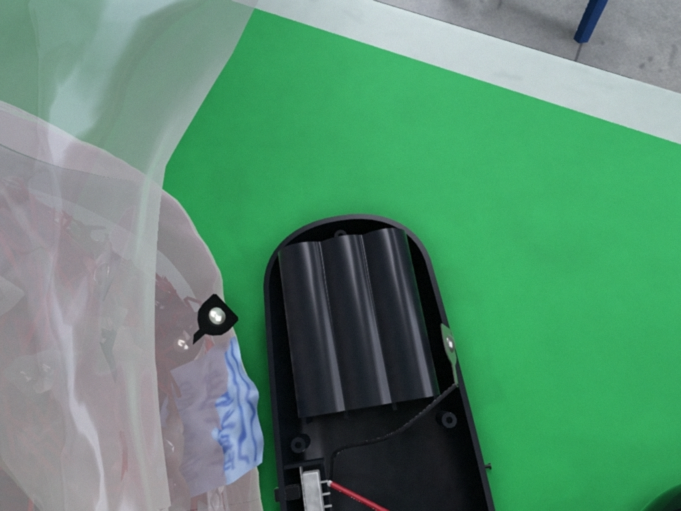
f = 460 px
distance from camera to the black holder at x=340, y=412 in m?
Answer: approx. 0.155 metres
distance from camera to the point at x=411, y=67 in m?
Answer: approx. 0.197 metres
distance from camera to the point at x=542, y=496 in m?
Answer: approx. 0.148 metres
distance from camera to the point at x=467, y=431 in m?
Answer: approx. 0.137 metres
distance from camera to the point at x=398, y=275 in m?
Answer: approx. 0.143 metres
